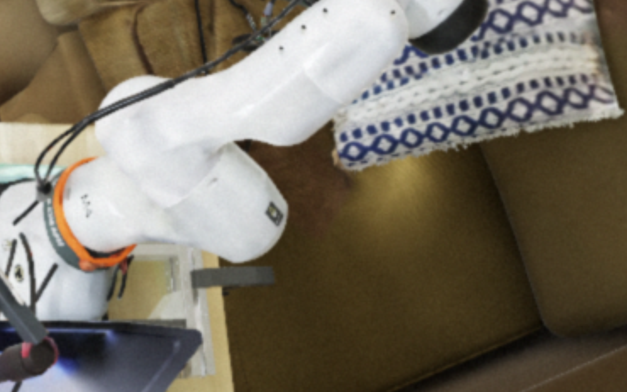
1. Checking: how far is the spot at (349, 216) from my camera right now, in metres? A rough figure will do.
Its depth is about 3.3 metres.
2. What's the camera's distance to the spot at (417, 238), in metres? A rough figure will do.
About 3.4 metres.
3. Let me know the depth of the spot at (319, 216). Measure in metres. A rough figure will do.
3.3 metres or so.
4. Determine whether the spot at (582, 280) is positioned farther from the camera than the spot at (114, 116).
Yes.
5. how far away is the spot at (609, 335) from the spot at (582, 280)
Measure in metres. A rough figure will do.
Looks like 0.2 metres.
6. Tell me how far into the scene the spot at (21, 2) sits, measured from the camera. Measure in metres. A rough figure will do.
The depth is 3.3 metres.
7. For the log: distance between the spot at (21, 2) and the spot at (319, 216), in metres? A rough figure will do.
Estimated: 0.6 metres.
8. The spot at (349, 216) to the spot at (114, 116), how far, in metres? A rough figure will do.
That's roughly 1.1 metres.
